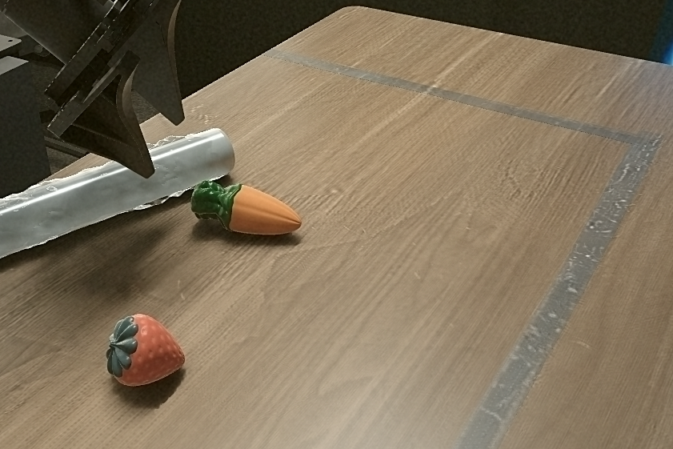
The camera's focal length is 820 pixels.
Q1. Which lies at a shorter distance from the camera: the orange toy carrot @ [238, 202] or the red toy fruit @ [130, 349]?
A1. red toy fruit

Q2. The orange toy carrot @ [238, 202], length end to end? In centimeters, please.
A2. 9.0

Q3. Tell me the width of the red toy fruit @ [130, 349] in the real world. In centimeters, please.
A3. 4.6

Q4. Determine the physical width of the orange toy carrot @ [238, 202]. In centimeters, please.
A4. 3.8

